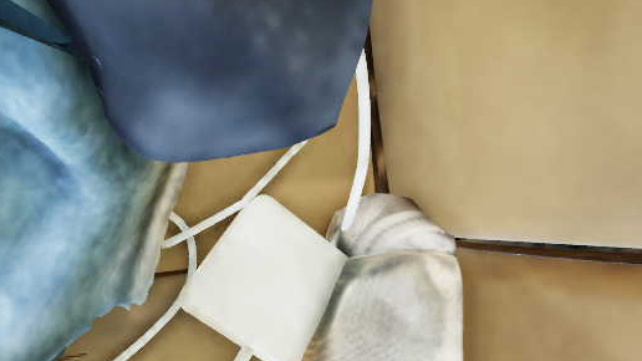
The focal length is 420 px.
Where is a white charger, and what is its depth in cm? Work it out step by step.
Position in the image: (255, 309)
Endpoints: (205, 258), (311, 337)
Span in the image = √((311 - 205)² + (337 - 258)²) = 132 px
Actual span ≈ 6.9 cm
Depth = focal length × actual span / span in the image = 420 × 6.9 / 132 = 22.0 cm
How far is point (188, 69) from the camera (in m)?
0.096
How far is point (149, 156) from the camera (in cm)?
12.4
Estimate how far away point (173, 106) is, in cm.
10.5
